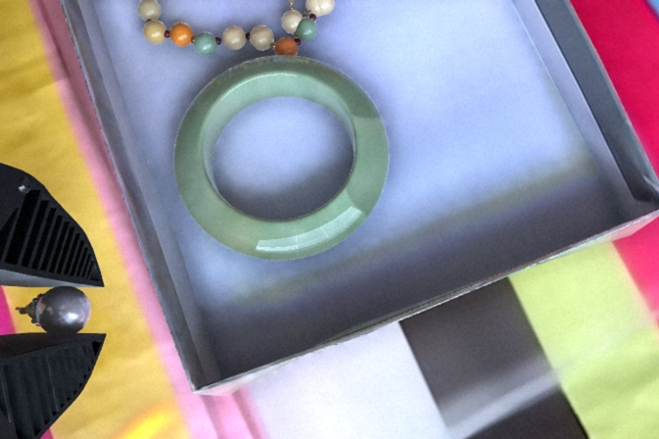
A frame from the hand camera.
Q1. How far to the side of the end effector does the multicolour bead bracelet seen at 294,18 lie?
Options: left 0.056 m | right 0.056 m
A1. right 0.056 m

Q2. Which way should you move, and how far in each direction, so you point directly at the green jade bangle seen at 320,225?
Options: right 0.070 m / up 0.030 m | left 0.070 m / up 0.030 m | right 0.070 m / down 0.030 m | left 0.070 m / down 0.030 m
A2. right 0.070 m / up 0.030 m

Q3. if the hand moves 0.03 m straight ahead, does it still fall short of the multicolour bead bracelet seen at 294,18
Options: No | Yes
A3. Yes

